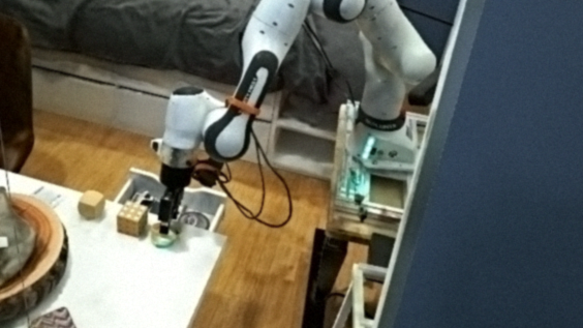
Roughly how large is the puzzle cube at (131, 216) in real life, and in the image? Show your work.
True size: about 7.6 cm
Edges: (127, 234), (136, 203)
Size in the image = sqrt((136 - 127)^2 + (234 - 203)^2) = 32 px
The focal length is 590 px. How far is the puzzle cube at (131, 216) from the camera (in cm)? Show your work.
Distance from the camera = focal length * true size / size in the image = 590 * 7.6 / 32 = 140.1 cm
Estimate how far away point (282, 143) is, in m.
2.98
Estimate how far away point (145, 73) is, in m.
2.75
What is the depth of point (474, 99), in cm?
68.7
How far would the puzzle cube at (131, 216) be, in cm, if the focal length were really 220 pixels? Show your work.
Distance from the camera = focal length * true size / size in the image = 220 * 7.6 / 32 = 52.2 cm
